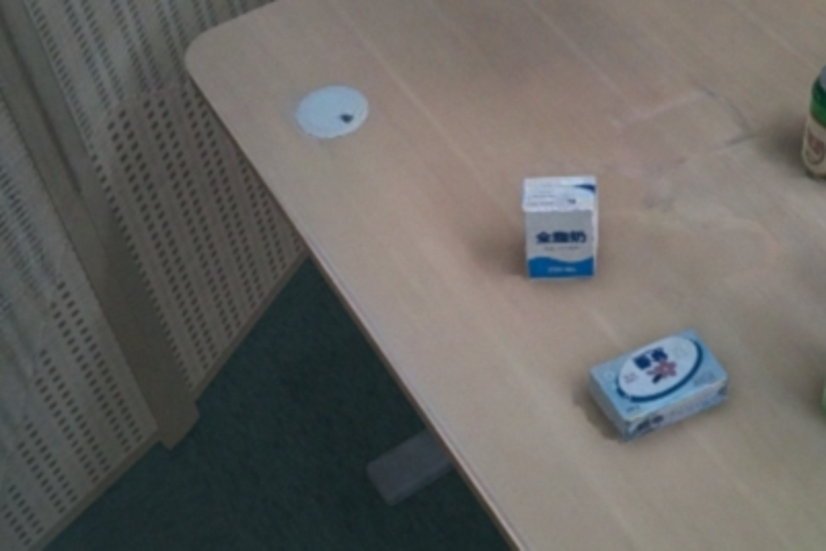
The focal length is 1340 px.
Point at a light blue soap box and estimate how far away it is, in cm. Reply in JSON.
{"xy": [683, 381], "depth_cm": 113.5}
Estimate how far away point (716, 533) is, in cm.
107.9
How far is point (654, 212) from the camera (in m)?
1.304
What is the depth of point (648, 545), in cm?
107.5
